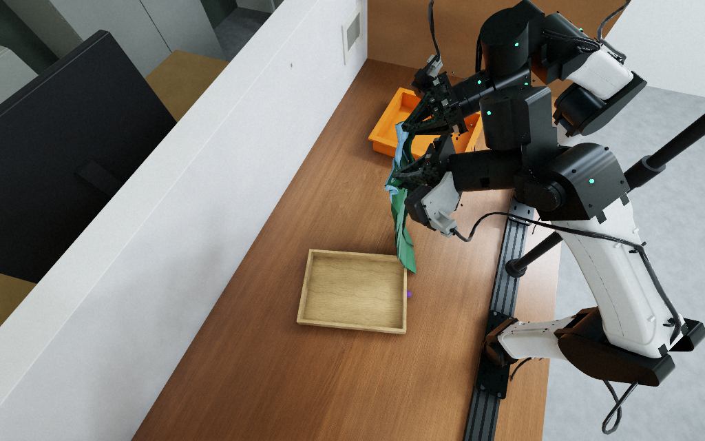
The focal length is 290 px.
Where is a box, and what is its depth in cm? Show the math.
Position in the image: (365, 294)
Endpoints: (303, 285), (410, 296)
Apparent size = sqrt((410 - 303)**2 + (296 - 285)**2) = 108 px
True size ~ 30.7 cm
Depth = focal length * true size / apparent size = 290 * 30.7 / 108 = 82.4 cm
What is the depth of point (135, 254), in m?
0.558
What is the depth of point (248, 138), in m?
0.759
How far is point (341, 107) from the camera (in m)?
1.229
